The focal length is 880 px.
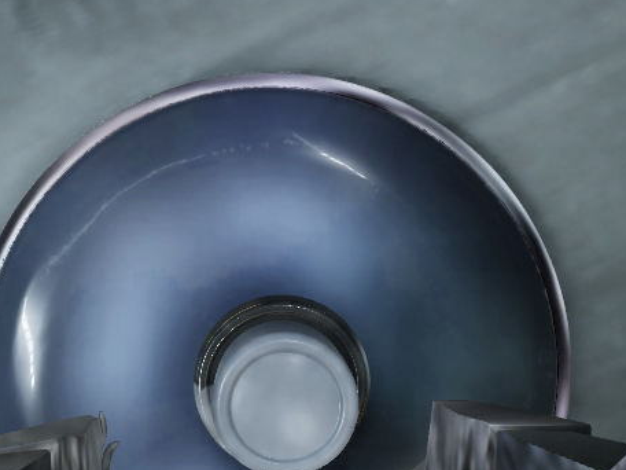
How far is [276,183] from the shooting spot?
0.550 feet

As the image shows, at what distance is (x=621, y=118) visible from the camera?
0.611ft

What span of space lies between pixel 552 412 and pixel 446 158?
0.06m

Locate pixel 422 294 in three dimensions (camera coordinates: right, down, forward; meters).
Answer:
(0.021, 0.011, 0.171)

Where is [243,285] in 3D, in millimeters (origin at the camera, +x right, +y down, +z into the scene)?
(-13, 10, 168)

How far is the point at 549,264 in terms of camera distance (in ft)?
0.59

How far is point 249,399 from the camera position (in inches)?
6.03

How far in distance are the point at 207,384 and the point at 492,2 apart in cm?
9.5

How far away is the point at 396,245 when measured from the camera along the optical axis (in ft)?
0.56

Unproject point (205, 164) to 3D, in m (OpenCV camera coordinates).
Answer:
(-0.021, -0.013, 0.167)

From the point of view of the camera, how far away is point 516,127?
0.605 ft

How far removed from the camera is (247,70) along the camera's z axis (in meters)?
0.18

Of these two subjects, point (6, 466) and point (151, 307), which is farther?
point (151, 307)

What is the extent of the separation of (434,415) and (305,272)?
4.6 centimetres

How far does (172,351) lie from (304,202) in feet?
0.12

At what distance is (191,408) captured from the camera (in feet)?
0.55

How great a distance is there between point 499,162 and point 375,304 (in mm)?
41

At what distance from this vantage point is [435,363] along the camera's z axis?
17.2 cm

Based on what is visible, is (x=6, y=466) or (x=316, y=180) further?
(x=316, y=180)

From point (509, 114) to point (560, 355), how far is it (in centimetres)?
5.0
